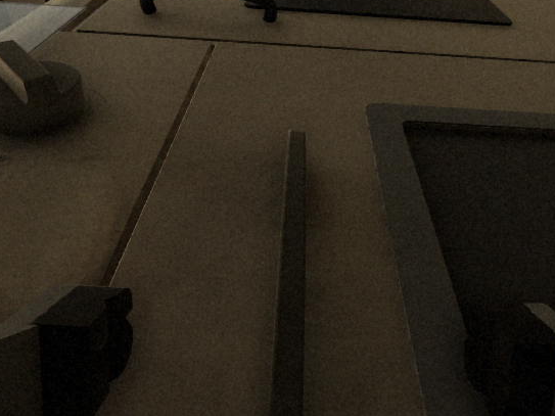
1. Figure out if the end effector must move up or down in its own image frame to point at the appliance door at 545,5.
Up.
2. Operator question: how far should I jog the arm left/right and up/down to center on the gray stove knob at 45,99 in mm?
98mm to the left, 48mm up.
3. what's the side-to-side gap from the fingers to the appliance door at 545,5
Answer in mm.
210mm to the right.
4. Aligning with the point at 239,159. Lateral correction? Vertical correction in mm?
23mm to the left, 25mm up.
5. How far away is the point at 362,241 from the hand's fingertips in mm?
44mm.
